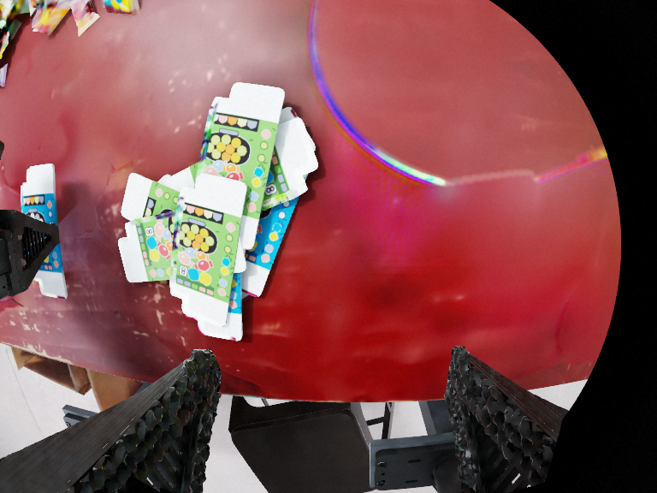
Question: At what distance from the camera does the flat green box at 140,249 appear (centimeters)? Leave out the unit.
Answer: 28.5

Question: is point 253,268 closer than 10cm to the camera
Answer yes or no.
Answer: no

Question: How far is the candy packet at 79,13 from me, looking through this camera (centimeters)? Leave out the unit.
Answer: 23.5

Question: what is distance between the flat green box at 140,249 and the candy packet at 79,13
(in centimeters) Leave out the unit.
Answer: 27.4

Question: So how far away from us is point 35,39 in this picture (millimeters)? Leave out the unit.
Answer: 250

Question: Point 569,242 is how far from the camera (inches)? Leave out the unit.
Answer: 10.9

